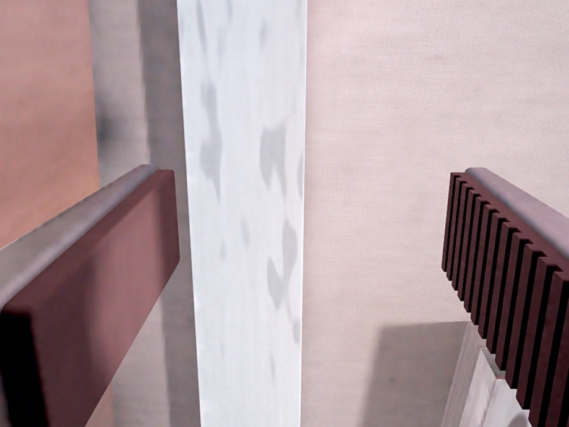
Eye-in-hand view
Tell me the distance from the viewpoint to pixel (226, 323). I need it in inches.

9in.

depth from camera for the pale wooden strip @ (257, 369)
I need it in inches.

9in.

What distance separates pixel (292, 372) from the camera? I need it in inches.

9in.

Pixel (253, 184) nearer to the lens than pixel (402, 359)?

Yep.

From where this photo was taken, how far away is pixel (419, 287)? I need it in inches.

9in.

